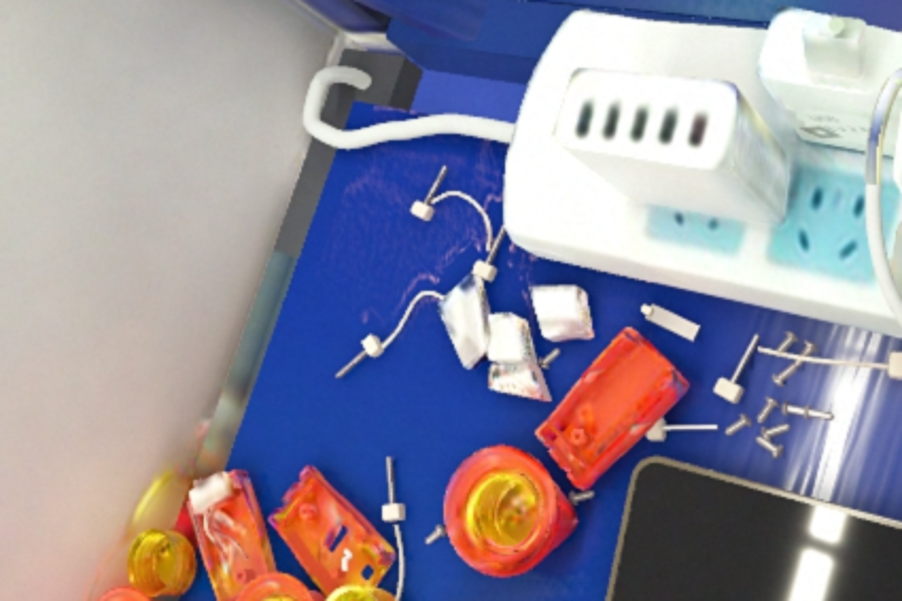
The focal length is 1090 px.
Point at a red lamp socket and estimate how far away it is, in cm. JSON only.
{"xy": [495, 504], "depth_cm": 40.3}
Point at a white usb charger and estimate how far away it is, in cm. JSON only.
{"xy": [720, 149], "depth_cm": 30.9}
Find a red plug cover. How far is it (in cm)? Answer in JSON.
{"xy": [315, 521], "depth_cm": 44.4}
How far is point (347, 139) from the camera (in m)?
0.487
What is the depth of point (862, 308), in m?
0.334
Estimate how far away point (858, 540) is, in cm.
32.7
